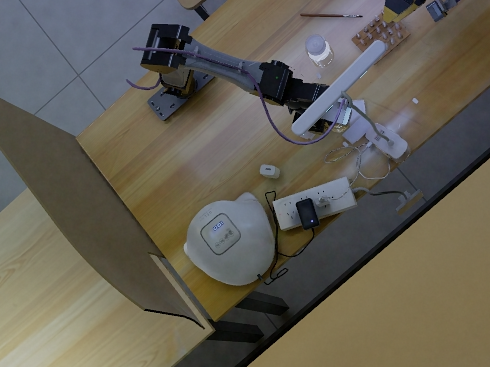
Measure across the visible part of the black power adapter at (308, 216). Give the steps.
True size ≈ 7.6 cm
Edges: (303, 200), (313, 230)
Size in pixels = √((313 - 303)² + (230 - 200)²) = 32 px
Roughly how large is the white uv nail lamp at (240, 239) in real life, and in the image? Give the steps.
True size ≈ 21.3 cm
Edges: (188, 256), (271, 230)
Size in pixels = √((271 - 188)² + (256 - 230)²) = 87 px
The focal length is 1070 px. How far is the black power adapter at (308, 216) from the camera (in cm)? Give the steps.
Distance from the camera = focal length × true size / size in pixels = 1070 × 7.6 / 32 = 254.1 cm
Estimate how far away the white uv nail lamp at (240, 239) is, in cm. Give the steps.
Distance from the camera = focal length × true size / size in pixels = 1070 × 21.3 / 87 = 262.0 cm
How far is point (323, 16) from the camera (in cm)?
260.8
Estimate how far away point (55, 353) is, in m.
2.68
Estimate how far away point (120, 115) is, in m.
2.72
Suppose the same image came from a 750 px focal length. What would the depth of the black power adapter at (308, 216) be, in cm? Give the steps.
Distance from the camera = focal length × true size / size in pixels = 750 × 7.6 / 32 = 178.1 cm
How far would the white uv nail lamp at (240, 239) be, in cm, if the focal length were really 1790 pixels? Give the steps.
Distance from the camera = focal length × true size / size in pixels = 1790 × 21.3 / 87 = 438.2 cm
